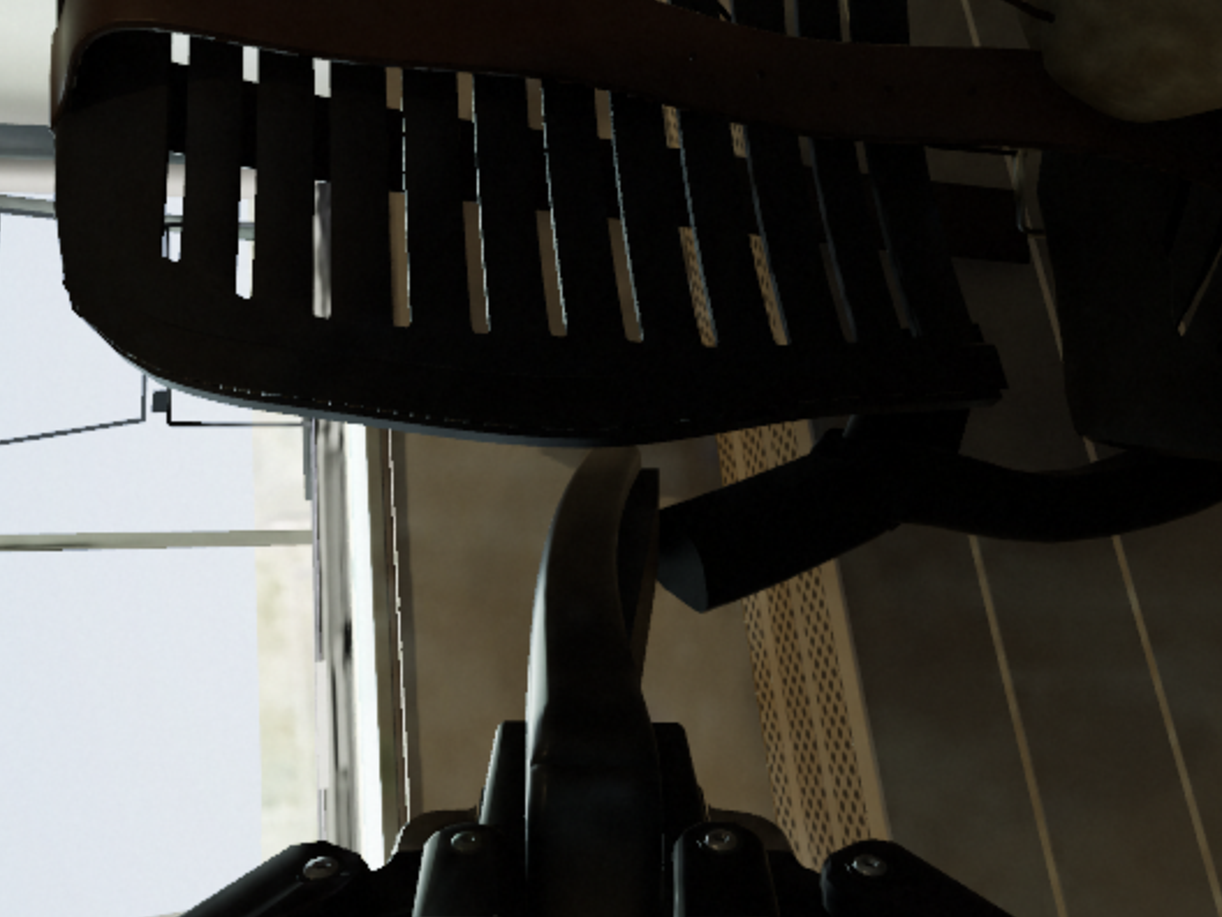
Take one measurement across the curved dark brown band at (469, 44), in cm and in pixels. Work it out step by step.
Real size ~ 34.7 cm
Edges: (58, 22), (1050, 77)
Apparent size = sqrt((1050 - 58)**2 + (77 - 22)**2) = 994 px
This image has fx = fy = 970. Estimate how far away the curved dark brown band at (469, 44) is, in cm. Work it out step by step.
Distance from the camera = focal length * real size / apparent size = 970 * 34.7 / 994 = 33.9 cm
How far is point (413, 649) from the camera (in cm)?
46.8
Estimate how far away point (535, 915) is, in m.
0.138
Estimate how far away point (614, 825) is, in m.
0.135
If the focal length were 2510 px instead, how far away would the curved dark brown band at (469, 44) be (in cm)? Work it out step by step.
Distance from the camera = focal length * real size / apparent size = 2510 * 34.7 / 994 = 87.6 cm
